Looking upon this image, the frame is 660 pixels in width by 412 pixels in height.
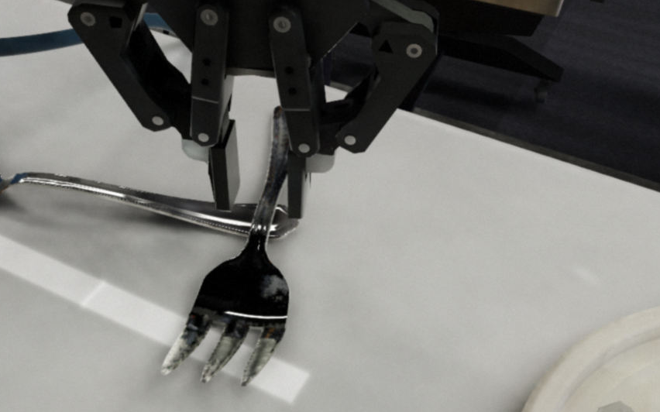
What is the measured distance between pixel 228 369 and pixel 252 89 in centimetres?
20.2

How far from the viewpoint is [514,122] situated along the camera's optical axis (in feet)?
6.453

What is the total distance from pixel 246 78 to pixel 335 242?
14.8cm

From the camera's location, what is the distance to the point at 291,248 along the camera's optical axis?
0.372 metres

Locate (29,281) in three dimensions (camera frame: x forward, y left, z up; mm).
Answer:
(349, 132, -33)

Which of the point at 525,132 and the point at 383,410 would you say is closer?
the point at 383,410

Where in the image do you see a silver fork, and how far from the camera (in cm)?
(246,292), 34.5 cm

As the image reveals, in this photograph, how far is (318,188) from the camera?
0.406m

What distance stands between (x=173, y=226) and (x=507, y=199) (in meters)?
0.168

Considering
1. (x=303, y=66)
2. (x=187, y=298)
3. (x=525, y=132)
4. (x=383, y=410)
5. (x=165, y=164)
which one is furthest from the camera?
(x=525, y=132)

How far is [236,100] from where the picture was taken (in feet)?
1.512

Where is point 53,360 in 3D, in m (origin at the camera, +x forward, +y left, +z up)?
(0.318, 0.111, -0.062)

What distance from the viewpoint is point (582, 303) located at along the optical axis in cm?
35.6

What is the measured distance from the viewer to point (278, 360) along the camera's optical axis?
32.4 cm

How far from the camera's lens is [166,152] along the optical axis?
422 mm

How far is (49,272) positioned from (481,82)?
1852 mm

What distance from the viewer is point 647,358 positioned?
12.39 inches

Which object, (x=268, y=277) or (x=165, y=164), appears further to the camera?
(x=165, y=164)
